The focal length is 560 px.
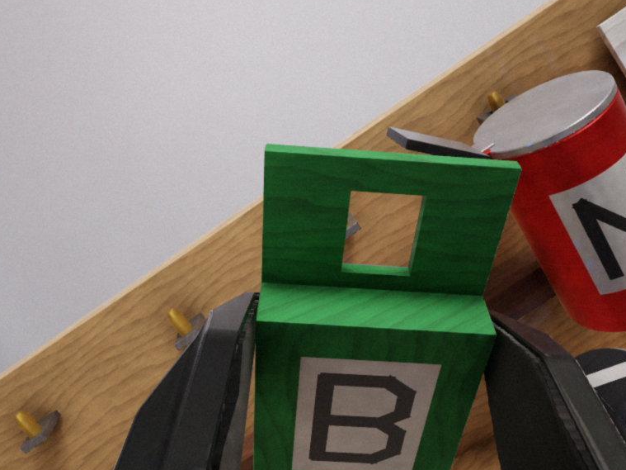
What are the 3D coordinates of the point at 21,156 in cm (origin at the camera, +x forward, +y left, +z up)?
(135.6, 70.5, 19.0)

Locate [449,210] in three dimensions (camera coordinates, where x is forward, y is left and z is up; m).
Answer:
(0.104, -0.025, 0.005)

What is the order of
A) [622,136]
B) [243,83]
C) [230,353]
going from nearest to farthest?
[230,353]
[622,136]
[243,83]

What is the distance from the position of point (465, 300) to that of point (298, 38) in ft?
4.390

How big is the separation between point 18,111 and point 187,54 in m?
0.420

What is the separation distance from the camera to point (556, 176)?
0.499 feet

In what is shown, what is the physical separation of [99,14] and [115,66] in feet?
0.393

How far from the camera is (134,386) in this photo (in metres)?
0.220

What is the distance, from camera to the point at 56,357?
214 mm

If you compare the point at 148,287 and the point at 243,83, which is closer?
the point at 148,287

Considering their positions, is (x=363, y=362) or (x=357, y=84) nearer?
(x=363, y=362)

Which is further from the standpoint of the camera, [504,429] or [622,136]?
[622,136]

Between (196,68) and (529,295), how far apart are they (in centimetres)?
126.9

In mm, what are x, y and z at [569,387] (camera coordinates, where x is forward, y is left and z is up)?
(86, -39, -23)

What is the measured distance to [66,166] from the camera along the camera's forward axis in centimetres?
137.4

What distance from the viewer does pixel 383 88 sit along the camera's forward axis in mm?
1413

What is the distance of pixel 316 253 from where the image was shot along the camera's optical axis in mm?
111

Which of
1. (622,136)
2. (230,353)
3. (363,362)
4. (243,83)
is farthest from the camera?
(243,83)

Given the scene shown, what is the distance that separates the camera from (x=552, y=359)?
91 mm

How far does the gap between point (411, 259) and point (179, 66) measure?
52.80 inches

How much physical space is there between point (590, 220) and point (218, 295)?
0.130m

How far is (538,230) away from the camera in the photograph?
0.167 meters

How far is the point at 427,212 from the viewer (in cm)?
10.5
